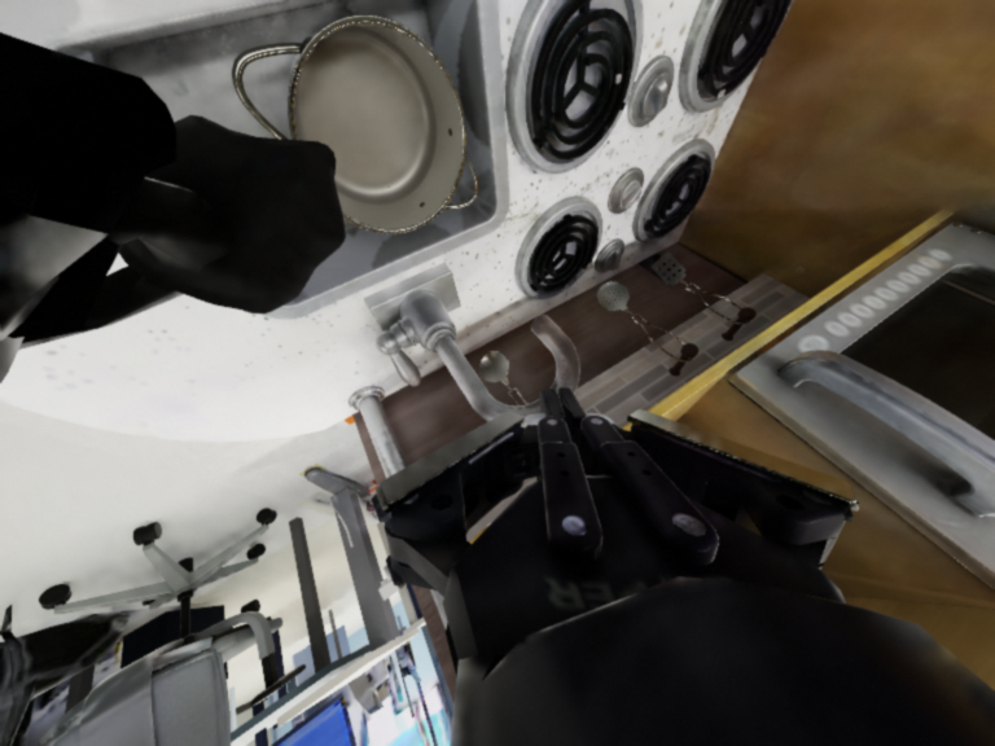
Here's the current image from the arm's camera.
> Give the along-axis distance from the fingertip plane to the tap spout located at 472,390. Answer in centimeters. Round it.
That'd be 8cm.
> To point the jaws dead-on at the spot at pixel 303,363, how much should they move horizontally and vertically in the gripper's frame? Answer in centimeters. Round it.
It's 24cm to the left and 2cm down in the gripper's frame.
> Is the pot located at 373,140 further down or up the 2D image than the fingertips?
The pot located at 373,140 is further up in the 2D image.
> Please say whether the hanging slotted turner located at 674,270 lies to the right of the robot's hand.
yes
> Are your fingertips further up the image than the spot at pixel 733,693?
Yes.
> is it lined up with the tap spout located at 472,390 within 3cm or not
no
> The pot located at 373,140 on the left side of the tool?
yes
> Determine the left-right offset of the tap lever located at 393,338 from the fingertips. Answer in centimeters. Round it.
From here, 14cm to the left.
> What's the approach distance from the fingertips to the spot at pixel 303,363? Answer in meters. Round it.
Estimated 0.14m.
